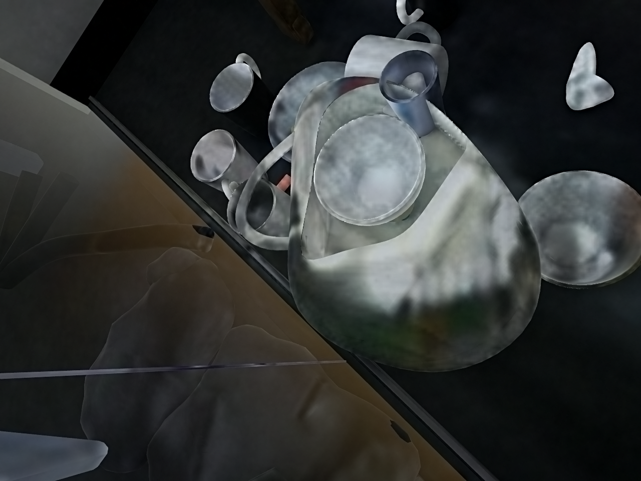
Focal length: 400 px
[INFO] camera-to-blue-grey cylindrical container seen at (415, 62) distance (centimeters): 43.7
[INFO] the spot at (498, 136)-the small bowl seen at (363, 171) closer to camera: small bowl seen at (363, 171)
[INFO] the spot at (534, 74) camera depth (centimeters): 58.4
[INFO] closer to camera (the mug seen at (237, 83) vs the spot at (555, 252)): spot at (555, 252)
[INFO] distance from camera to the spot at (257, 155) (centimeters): 78.0
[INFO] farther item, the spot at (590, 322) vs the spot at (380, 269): spot at (590, 322)
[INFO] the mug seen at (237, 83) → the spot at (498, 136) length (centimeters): 45.9
